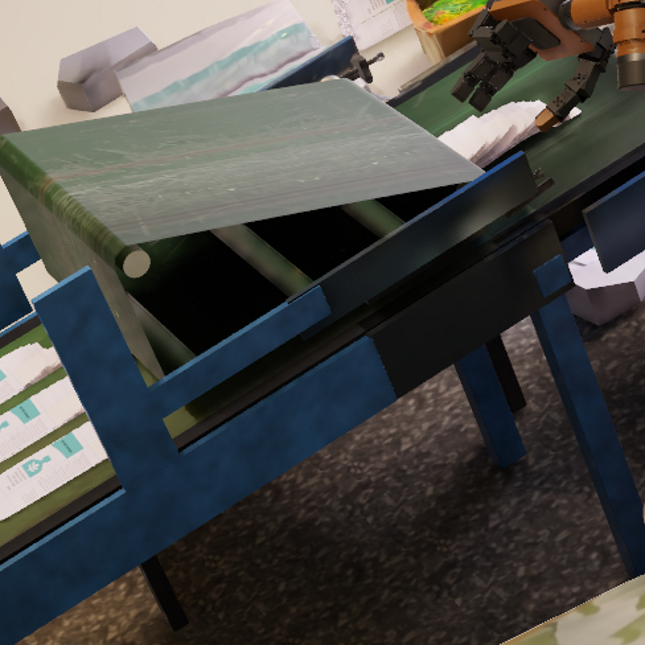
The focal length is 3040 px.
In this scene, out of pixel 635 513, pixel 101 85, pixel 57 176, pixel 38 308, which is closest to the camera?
pixel 38 308

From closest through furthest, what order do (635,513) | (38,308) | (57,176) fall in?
(38,308), (57,176), (635,513)

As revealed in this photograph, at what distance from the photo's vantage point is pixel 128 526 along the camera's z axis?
4197 millimetres

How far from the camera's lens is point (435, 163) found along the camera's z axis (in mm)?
4350

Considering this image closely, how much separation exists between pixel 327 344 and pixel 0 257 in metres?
0.57

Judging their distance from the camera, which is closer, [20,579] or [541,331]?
[20,579]

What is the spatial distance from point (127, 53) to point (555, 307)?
42.53 inches

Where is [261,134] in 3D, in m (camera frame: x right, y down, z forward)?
(-0.090, -0.275, 4.438)

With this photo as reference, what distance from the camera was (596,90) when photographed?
455.7cm

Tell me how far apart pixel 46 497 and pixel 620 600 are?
0.81m

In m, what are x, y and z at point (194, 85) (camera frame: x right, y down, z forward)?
(-0.207, -0.385, 4.932)

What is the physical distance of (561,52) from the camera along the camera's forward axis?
4.47 meters

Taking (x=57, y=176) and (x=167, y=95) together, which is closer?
(x=57, y=176)

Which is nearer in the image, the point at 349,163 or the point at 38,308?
the point at 38,308

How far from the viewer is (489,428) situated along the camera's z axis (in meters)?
5.03

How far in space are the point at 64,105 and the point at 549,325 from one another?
1156 millimetres

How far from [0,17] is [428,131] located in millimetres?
1231

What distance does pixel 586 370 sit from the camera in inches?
178.03

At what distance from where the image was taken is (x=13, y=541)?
4.16m

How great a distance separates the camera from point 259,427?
423.5 centimetres

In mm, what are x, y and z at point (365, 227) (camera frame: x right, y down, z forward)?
(62, -137, 4402)

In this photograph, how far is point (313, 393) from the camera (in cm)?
425.5

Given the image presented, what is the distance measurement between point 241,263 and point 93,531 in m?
0.50
